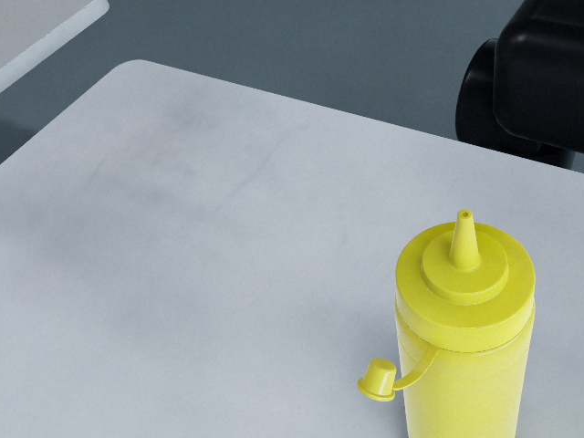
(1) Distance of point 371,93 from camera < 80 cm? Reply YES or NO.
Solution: NO
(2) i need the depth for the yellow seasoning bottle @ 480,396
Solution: 31.5 cm.
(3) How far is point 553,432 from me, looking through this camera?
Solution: Roughly 40.5 cm from the viewpoint.
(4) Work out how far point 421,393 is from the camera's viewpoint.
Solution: 33.4 cm from the camera.
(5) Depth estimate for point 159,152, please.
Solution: Roughly 65.5 cm from the viewpoint.
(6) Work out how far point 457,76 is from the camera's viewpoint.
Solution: Maybe 184.8 cm.
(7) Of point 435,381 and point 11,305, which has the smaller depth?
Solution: Point 435,381, it seems.
